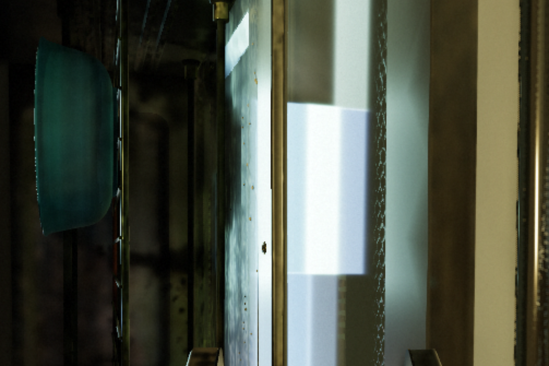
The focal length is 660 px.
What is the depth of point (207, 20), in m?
0.469
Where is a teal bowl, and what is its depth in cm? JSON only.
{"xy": [68, 83], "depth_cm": 35.5}
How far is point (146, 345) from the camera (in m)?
0.627
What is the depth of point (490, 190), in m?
0.276
